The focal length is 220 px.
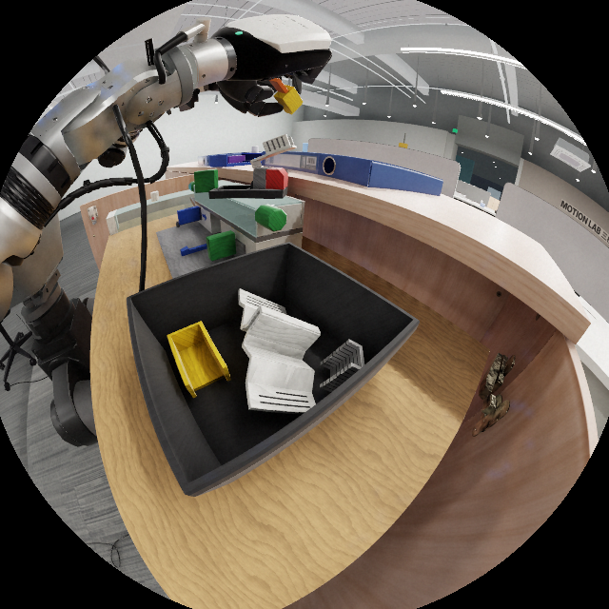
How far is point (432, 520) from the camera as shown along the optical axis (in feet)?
0.379

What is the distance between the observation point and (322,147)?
1.385 metres

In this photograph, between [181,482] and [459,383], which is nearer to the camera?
[181,482]

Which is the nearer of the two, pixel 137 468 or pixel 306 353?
pixel 137 468

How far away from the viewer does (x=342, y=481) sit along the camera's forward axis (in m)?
0.103

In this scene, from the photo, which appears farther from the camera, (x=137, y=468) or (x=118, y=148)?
(x=118, y=148)

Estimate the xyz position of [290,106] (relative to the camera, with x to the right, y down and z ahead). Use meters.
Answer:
(-0.022, -0.316, 0.257)

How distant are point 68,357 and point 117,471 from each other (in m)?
0.248

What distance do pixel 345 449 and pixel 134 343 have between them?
0.140 meters

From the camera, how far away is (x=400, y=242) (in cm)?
60.7

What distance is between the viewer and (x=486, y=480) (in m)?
0.096

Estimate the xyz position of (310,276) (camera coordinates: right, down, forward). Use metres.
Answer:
(0.005, -0.024, 0.191)

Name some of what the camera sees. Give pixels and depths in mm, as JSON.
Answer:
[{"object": "green block", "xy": [218, 249], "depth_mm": 267}, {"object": "yellow block", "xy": [288, 102], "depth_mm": 247}, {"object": "crumpled sheet", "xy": [284, 379], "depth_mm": 131}, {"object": "cartridge", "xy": [271, 185], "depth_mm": 246}, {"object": "yellow open container", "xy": [197, 348], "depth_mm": 161}, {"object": "blue folder", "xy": [358, 171], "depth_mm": 243}]

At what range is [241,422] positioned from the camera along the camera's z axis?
0.122 m

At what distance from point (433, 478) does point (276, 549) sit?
222 millimetres

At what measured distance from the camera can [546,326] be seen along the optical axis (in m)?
0.127

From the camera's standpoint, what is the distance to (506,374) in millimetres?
175

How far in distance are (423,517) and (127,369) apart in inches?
12.65
